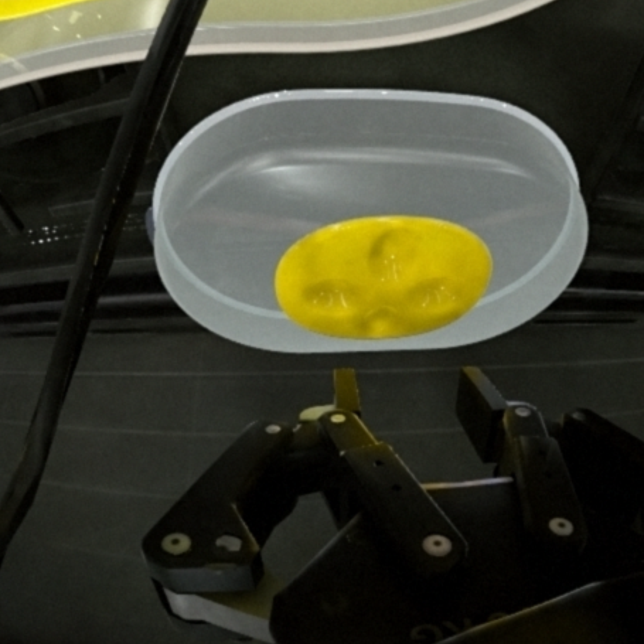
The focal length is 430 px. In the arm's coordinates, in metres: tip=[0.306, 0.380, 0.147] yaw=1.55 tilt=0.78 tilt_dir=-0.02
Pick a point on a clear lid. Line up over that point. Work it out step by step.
Clear lid: pixel (462, 205)
Going straight down, the gripper lands at: (393, 278)
Error right in the picture: about 0.025 m
Error up in the picture: about 0.039 m
Picture right, in the arm's axes = (cos(yaw), sin(yaw)) = (cos(1.55), sin(1.55)) = (0.021, 1.000)
Picture up, in the arm's axes = (-sin(yaw), cos(yaw)) = (-1.000, 0.021)
Move = error right * picture right + error up * picture up = 0.025 * (0.021, 1.000) + 0.039 * (-1.000, 0.021) = (-0.038, 0.026) m
Goal = tip + move = (0.306, 0.380) + (-0.038, 0.026) = (0.268, 0.406) m
Distance to move = sqrt((-0.038)^2 + 0.026^2) = 0.046 m
Lined up already (within 0.02 m)? 0.046 >= 0.02, so no
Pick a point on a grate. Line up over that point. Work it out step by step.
Grate: pixel (102, 104)
Going straight down, the gripper lands at: (393, 278)
Error right in the picture: about -0.131 m
Error up in the picture: about 0.072 m
Picture right, in the arm's axes = (cos(yaw), sin(yaw)) = (cos(1.55), sin(1.55)) = (0.021, 1.000)
Picture up, in the arm's axes = (-sin(yaw), cos(yaw)) = (-1.000, 0.021)
Move = error right * picture right + error up * picture up = -0.131 * (0.021, 1.000) + 0.072 * (-1.000, 0.021) = (-0.075, -0.129) m
Goal = tip + move = (0.306, 0.380) + (-0.075, -0.129) = (0.231, 0.251) m
Distance to move = sqrt((-0.075)^2 + (-0.129)^2) = 0.149 m
Lined up already (within 0.02 m)? 0.149 >= 0.02, so no
